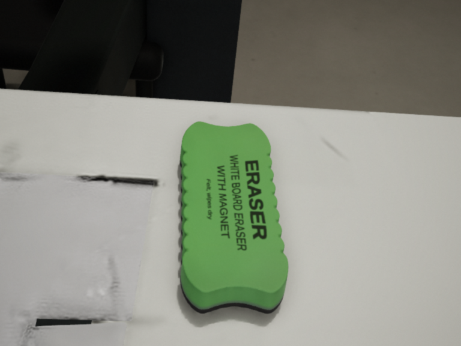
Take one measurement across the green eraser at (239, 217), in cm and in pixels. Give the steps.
True size ≈ 5.3 cm
Edges: (180, 217), (279, 217)
Size in pixels = 279 − 180 = 99 px
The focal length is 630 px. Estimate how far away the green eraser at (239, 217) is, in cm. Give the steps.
Depth = focal length × true size / size in pixels = 630 × 5.3 / 99 = 33.7 cm
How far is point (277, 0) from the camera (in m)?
1.98
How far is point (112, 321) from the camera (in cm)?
30.6
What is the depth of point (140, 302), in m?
0.31
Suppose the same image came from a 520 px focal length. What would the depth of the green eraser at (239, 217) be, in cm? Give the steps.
Depth = focal length × true size / size in pixels = 520 × 5.3 / 99 = 27.8 cm
